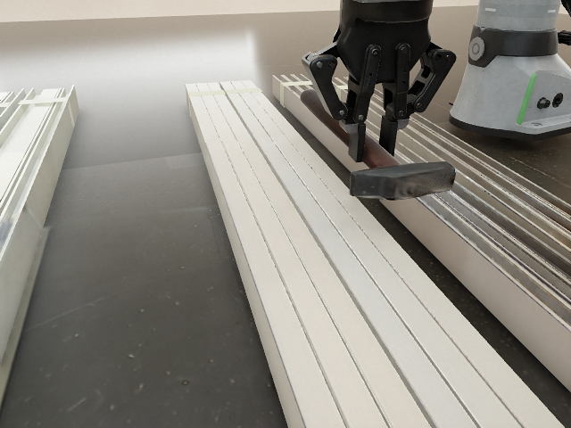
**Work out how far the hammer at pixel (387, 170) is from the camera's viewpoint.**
0.397 meters

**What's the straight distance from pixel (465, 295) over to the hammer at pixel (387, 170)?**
0.130 meters

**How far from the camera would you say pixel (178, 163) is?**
0.678 meters

